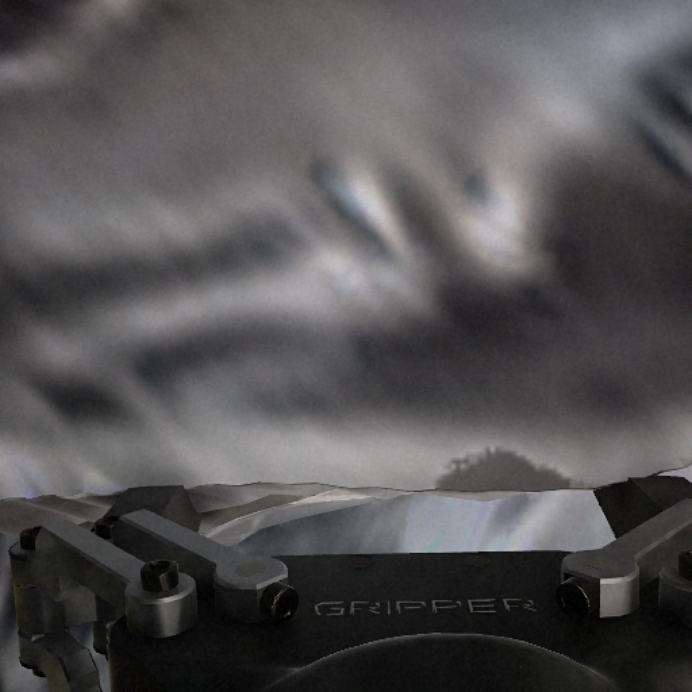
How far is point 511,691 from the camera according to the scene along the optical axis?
80 millimetres

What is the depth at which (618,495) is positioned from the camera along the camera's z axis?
7.64 inches

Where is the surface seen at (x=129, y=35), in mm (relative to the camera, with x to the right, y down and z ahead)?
(-47, -67, 176)

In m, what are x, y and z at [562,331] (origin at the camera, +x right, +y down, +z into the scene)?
(0.048, -0.003, 0.181)

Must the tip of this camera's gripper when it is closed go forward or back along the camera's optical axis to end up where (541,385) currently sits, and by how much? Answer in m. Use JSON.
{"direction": "back", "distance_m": 0.050}

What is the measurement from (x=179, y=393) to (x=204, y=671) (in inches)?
3.47

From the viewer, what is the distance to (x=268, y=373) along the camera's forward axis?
0.18m

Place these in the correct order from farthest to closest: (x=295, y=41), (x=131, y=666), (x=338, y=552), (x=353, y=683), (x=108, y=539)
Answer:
1. (x=338, y=552)
2. (x=295, y=41)
3. (x=108, y=539)
4. (x=131, y=666)
5. (x=353, y=683)

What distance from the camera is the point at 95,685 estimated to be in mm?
144

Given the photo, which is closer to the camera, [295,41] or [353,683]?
[353,683]

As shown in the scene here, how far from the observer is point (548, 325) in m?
0.18

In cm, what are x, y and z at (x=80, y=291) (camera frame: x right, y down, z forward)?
(-6.1, -1.3, 18.7)

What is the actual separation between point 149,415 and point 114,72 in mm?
77

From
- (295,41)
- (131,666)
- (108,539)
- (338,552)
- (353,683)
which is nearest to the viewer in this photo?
(353,683)

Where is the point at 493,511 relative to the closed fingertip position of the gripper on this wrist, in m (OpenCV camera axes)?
(0.038, 0.026, 0.054)

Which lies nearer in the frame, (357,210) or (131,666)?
(131,666)

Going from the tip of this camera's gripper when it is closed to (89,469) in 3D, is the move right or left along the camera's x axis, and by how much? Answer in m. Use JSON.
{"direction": "left", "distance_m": 0.075}

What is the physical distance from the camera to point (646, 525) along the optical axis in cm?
13.4

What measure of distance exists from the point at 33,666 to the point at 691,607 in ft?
0.38

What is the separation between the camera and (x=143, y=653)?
0.364 feet

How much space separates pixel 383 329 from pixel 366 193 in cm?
3.0

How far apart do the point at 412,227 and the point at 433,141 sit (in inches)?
0.75

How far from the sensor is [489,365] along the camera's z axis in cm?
18.4

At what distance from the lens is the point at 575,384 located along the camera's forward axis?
18.3 centimetres

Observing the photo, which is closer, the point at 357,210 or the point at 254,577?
the point at 254,577

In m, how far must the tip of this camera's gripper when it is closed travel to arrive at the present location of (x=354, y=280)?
0.07
